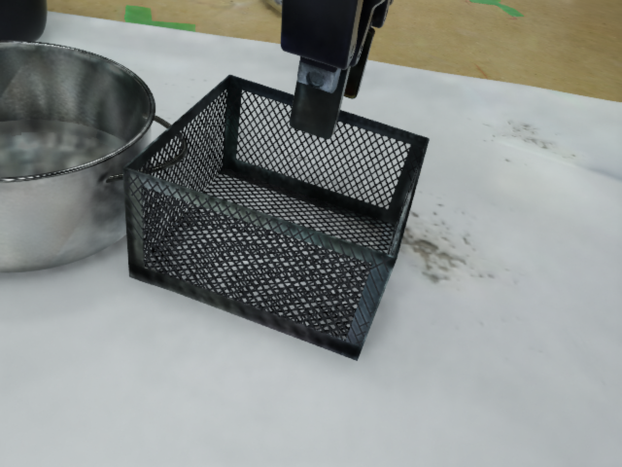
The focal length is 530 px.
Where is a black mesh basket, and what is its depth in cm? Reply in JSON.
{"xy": [275, 180], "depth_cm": 31.0}
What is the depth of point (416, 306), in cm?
26.0
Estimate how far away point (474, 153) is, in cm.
38.7
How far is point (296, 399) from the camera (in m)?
0.210
